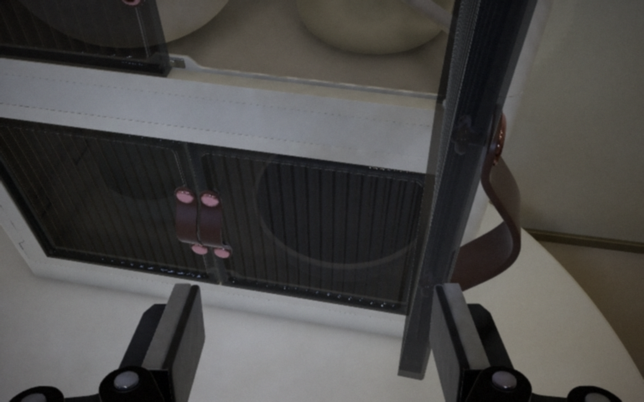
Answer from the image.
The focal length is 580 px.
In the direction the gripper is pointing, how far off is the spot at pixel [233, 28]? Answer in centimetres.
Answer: ~37.9 centimetres
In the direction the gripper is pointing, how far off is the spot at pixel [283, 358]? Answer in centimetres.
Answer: ~32.1 centimetres
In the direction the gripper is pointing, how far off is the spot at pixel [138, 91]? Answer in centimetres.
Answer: ~26.0 centimetres
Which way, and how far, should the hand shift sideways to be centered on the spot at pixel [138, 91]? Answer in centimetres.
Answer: Left by 13.0 centimetres
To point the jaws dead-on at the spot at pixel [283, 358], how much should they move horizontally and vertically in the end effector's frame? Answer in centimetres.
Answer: Left by 3.8 centimetres / down by 29.9 centimetres
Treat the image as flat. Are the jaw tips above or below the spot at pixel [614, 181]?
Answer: Below
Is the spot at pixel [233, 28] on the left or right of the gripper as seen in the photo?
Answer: Left
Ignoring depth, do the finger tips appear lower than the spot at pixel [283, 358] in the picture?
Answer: No
